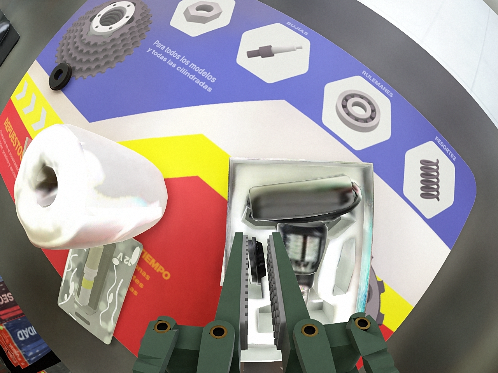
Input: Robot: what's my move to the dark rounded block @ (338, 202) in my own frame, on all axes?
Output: 0.054m right, 0.025m up and 0.018m forward.
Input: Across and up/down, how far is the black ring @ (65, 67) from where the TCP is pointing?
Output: 0.239m left and 0.153m up.
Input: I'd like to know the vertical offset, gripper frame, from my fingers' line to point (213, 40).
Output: 0.156m up.
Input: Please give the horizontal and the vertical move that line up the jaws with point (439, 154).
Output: 0.195m right and 0.051m up.
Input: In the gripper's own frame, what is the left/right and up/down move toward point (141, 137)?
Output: 0.110m left and 0.058m up.
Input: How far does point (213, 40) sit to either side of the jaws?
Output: 0.043m left.
